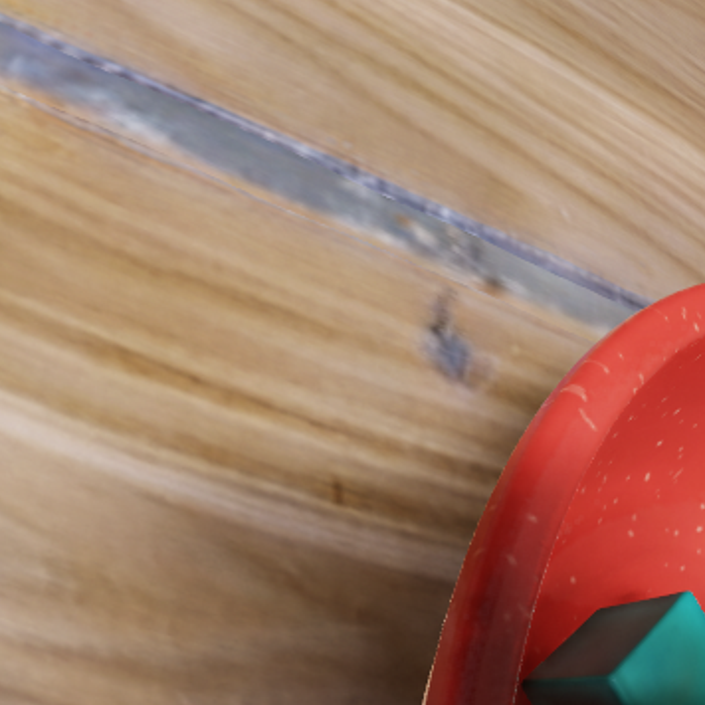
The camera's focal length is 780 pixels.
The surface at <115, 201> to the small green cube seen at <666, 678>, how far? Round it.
Around 14 cm.
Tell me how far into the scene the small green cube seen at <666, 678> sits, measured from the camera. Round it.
Estimated at 11 cm.
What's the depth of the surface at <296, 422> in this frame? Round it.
Around 16 cm.
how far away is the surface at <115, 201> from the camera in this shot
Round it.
Looks like 16 cm.
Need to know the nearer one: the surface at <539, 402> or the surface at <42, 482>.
the surface at <42, 482>
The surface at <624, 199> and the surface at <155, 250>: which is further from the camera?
The surface at <624, 199> sits farther back.
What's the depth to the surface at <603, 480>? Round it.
Maybe 14 cm.
